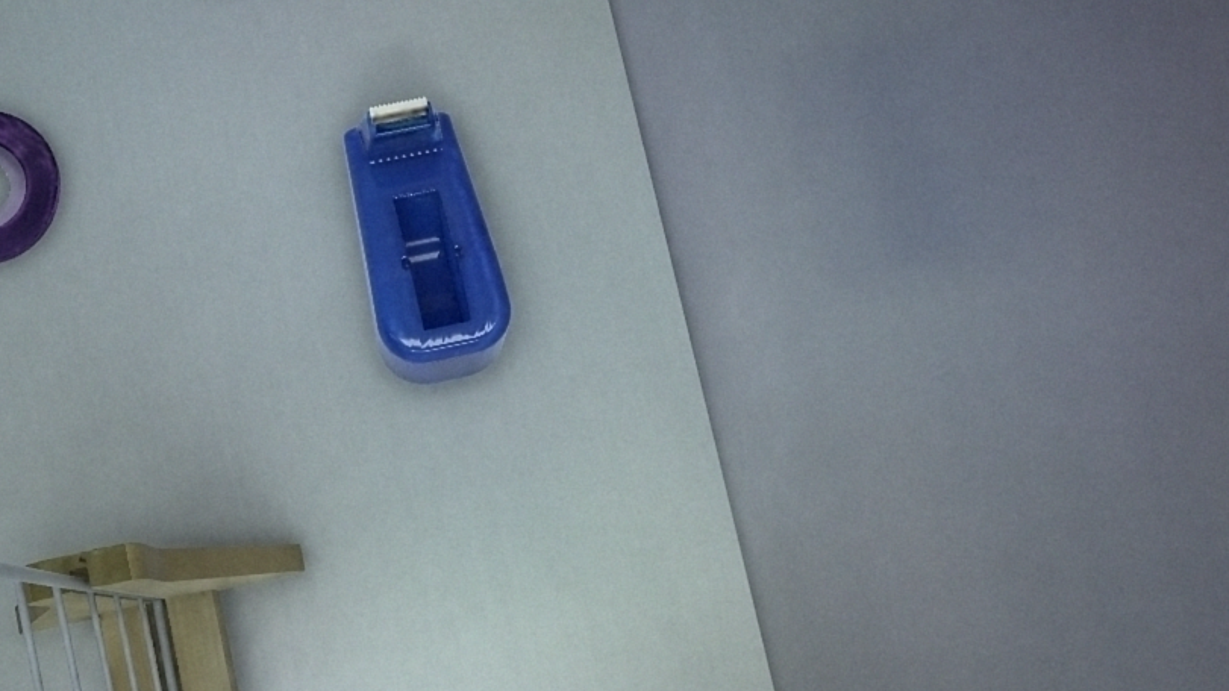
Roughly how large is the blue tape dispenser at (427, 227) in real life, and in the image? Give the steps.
True size ≈ 12.1 cm
Edges: (406, 101), (453, 380)
Size in pixels = √((453 - 406)² + (380 - 101)²) = 283 px
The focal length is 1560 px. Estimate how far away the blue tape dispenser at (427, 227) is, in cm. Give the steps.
Depth = focal length × true size / size in pixels = 1560 × 12.1 / 283 = 66.7 cm
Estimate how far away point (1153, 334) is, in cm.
31.6
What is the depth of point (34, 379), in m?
0.688
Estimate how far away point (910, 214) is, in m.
0.429
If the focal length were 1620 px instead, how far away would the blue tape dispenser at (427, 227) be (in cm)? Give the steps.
Depth = focal length × true size / size in pixels = 1620 × 12.1 / 283 = 69.3 cm
